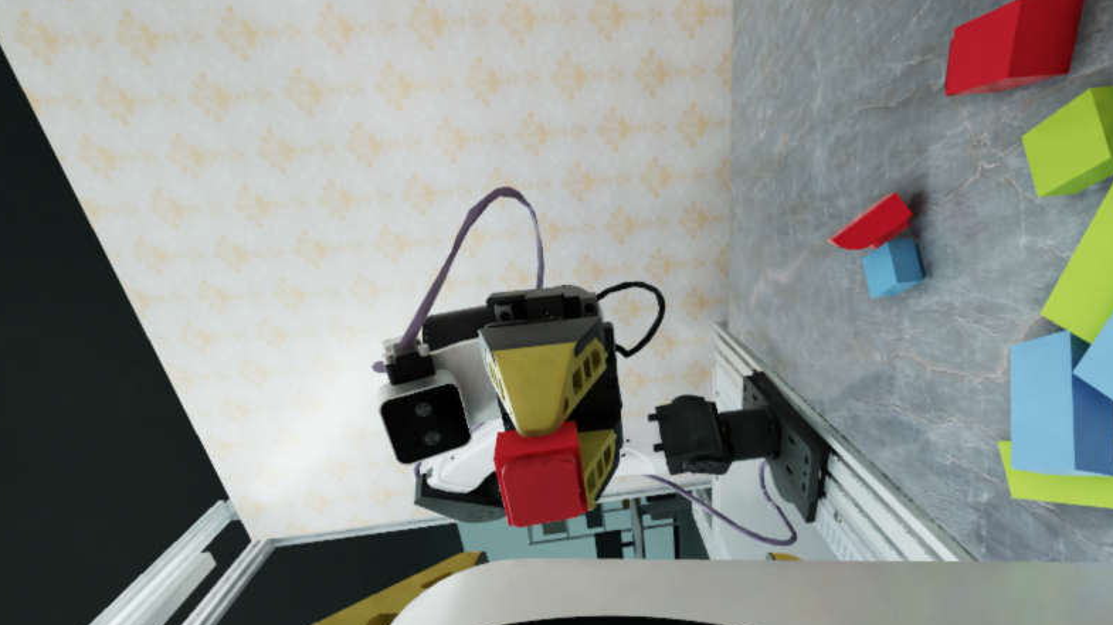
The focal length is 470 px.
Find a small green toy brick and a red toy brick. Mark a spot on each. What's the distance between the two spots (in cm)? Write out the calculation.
Small green toy brick: pixel (1076, 141), depth ~ 20.1 cm
Red toy brick: pixel (1049, 21), depth ~ 21.4 cm
Difference across the image ~ 6.1 cm
Depth difference = 21.4 - 20.1 = 1.3 cm
Distance = sqrt(difference across the image**2 + depth difference**2) = sqrt(6.1**2 + 1.3**2) = 6.2 cm
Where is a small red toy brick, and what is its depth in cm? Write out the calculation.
Pixel: (545, 479)
Edges: (533, 436), (547, 522)
Span in the image = sqrt((547 - 533)**2 + (522 - 436)**2) = 87 px
Physical span ~ 3.3 cm
Distance from the camera = focal length * physical span / span in the image = 470 * 3.3 / 87 = 17.8 cm
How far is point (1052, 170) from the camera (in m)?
0.21
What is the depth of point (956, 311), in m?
0.30
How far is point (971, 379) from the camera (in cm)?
29.9
